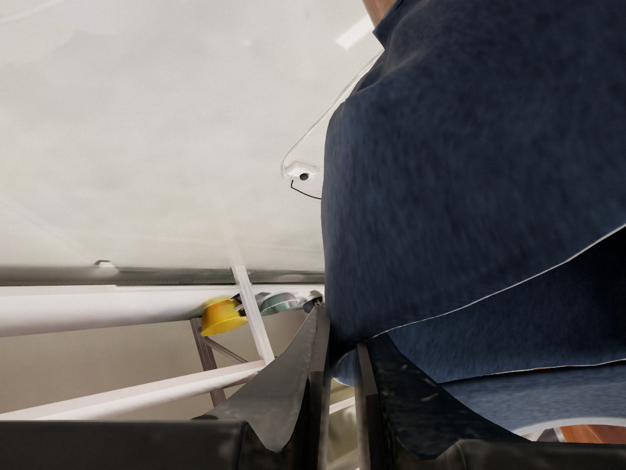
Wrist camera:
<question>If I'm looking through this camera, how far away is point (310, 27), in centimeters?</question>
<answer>About 143.2 centimeters.</answer>
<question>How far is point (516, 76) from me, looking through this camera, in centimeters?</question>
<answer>About 8.2 centimeters.</answer>
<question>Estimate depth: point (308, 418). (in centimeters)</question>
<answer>About 8.8 centimeters.</answer>
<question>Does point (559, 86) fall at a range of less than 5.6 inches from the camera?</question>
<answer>Yes.</answer>
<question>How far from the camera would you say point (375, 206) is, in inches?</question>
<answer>About 4.0 inches.</answer>
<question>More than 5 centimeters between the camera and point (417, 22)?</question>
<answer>Yes.</answer>
